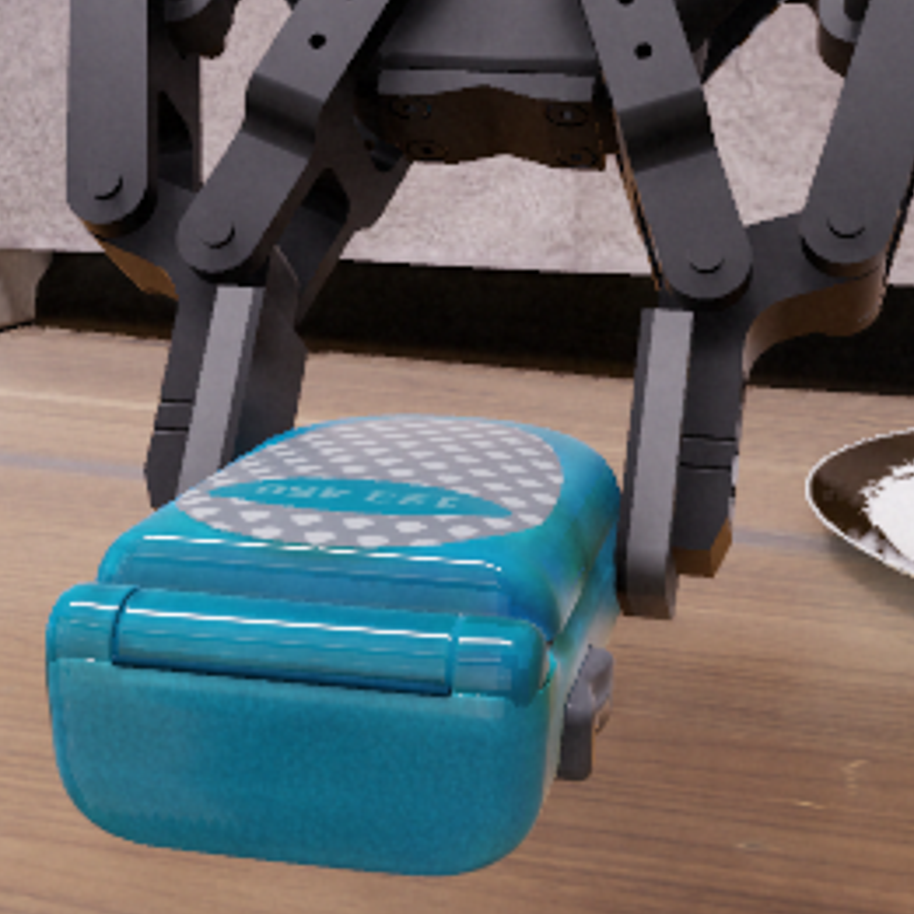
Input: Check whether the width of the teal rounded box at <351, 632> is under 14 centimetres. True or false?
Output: True
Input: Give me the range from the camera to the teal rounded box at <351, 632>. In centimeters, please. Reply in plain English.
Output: It's roughly 15.4 centimetres from the lens.
